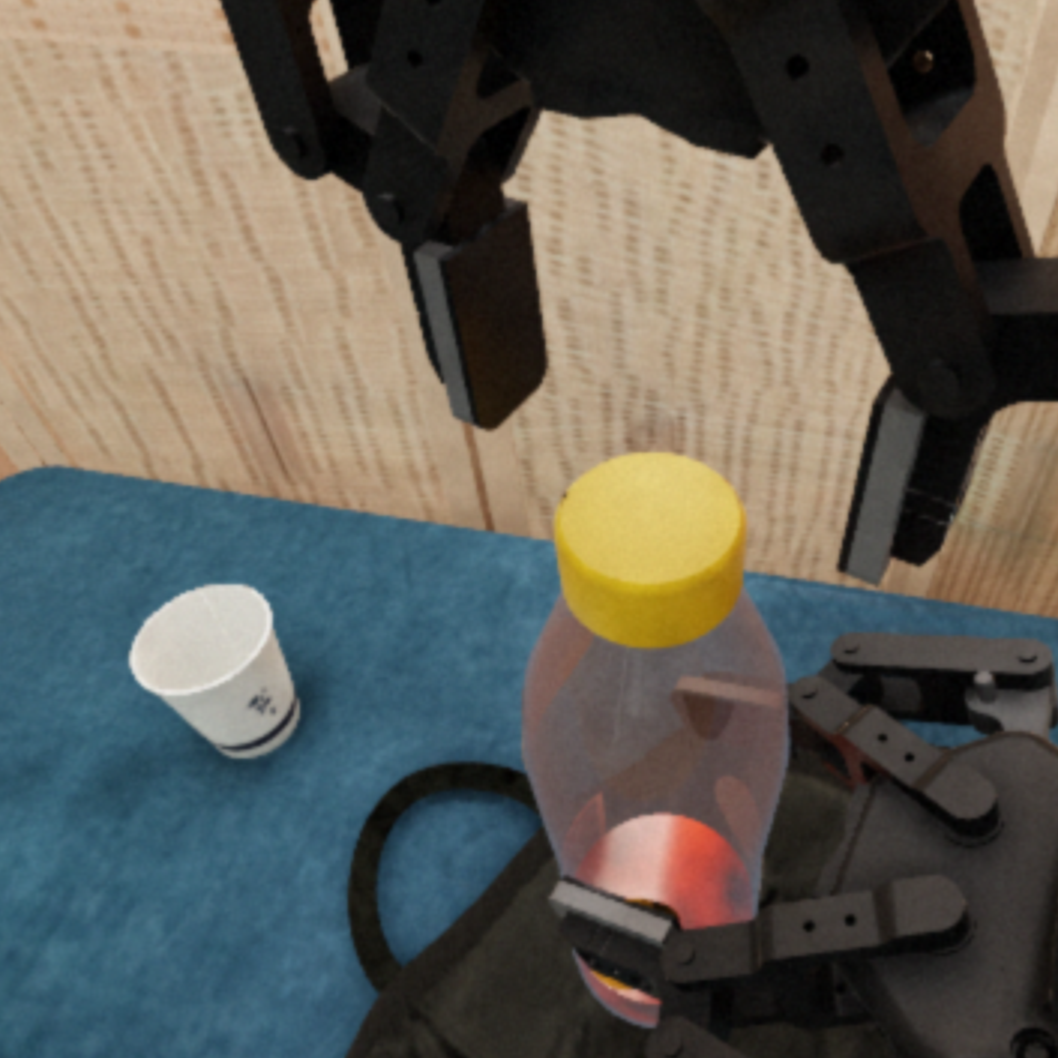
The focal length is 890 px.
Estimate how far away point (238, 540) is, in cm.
66.2
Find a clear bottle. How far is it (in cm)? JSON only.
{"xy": [678, 630], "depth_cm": 16.2}
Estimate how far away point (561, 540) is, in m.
0.161
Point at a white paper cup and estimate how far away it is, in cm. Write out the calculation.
Pixel: (193, 633)
Endpoints: (162, 607), (296, 719)
Size in pixels = √((296 - 162)² + (719 - 607)²) = 175 px
Physical size ≈ 10.2 cm
Depth = focal length · physical size / size in pixels = 890 · 10.2 / 175 = 51.9 cm
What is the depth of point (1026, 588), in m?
0.923
